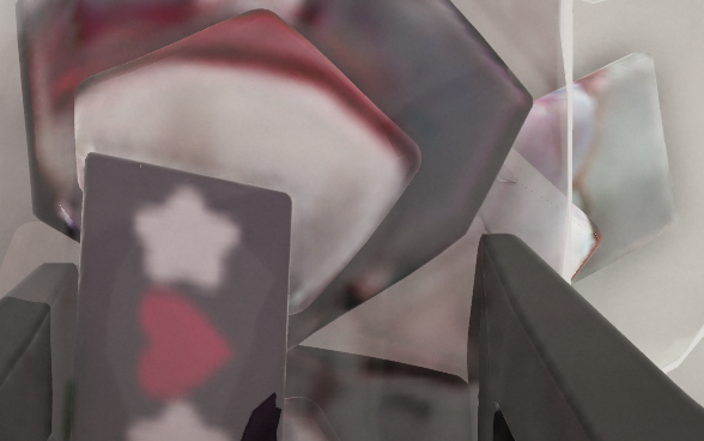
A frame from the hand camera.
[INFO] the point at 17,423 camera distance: 8.0 cm
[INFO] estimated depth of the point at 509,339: 8.4 cm
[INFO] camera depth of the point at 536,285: 8.6 cm
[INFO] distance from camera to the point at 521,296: 8.4 cm
